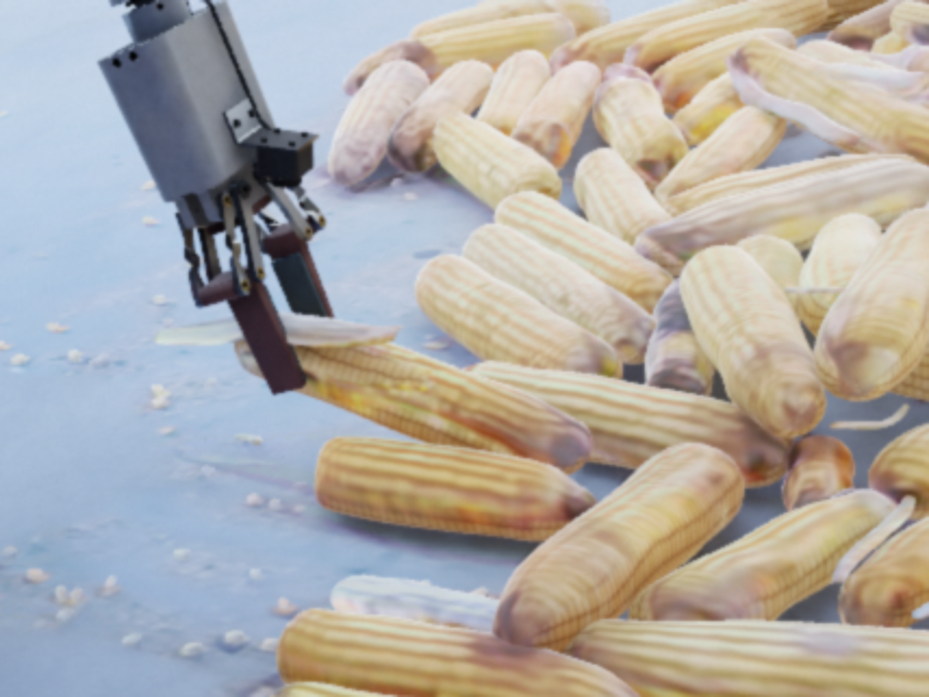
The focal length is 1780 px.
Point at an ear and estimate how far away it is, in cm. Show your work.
Position in the image: (393, 400)
Edges: (287, 334), (590, 454)
Size in the image = sqrt((590 - 287)^2 + (454 - 334)^2) = 326 px
Real size: about 17.4 cm
Depth = focal length * real size / size in the image = 1780 * 17.4 / 326 = 95.0 cm
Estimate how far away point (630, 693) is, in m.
0.740
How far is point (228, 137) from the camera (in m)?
0.931
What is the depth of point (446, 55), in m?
1.625
